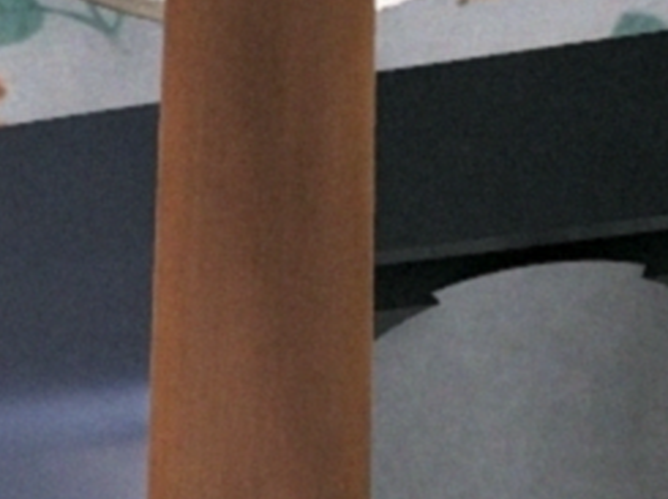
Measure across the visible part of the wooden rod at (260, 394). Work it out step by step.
Actual size ≈ 2.6 cm
Edge pixels: (150, 393), (370, 396)
Size in the image = √((370 − 150)² + (396 − 393)²) = 220 px
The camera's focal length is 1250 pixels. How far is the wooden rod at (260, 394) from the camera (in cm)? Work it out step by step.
Depth = focal length × actual size ÷ size in the image = 1250 × 2.6 ÷ 220 = 14.8 cm
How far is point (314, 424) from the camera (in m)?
0.14
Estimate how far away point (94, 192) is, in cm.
52.6
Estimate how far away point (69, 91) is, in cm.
34.5
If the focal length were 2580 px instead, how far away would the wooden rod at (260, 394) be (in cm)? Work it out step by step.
Depth = focal length × actual size ÷ size in the image = 2580 × 2.6 ÷ 220 = 30.5 cm
